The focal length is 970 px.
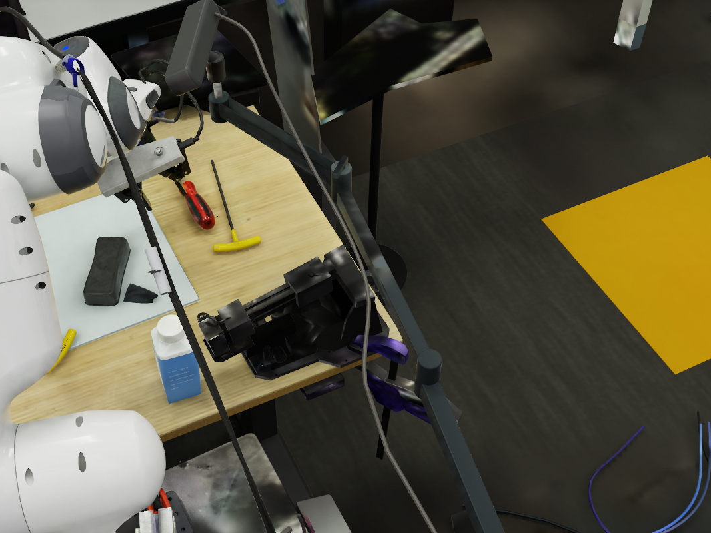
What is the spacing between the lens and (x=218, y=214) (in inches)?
66.21

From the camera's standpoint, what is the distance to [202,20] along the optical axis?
1.197 m

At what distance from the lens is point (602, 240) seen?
268.3cm

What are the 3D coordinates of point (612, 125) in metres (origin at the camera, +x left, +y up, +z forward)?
(-0.789, 0.433, 3.003)

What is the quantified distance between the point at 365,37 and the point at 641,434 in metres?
1.113

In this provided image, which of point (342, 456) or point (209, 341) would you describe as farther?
point (342, 456)

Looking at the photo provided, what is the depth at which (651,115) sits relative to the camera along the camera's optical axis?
9.966 feet

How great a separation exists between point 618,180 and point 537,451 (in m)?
0.964

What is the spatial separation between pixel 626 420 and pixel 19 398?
1.448m

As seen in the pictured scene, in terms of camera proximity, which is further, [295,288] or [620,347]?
[620,347]

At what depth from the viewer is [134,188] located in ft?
3.275

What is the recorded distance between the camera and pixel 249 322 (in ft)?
4.524

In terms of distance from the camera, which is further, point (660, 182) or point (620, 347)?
point (660, 182)

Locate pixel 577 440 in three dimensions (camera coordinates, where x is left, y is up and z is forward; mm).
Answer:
(-516, -405, 2269)

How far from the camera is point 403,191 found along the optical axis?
279.8 centimetres

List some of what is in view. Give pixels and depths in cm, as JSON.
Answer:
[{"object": "red screwdriver", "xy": [195, 208], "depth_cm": 164.8}, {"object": "black eraser", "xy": [98, 289], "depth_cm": 152.4}, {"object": "yellow hex key", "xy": [248, 243], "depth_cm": 162.4}]

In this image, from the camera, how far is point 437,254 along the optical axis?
2.640 meters

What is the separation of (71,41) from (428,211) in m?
1.529
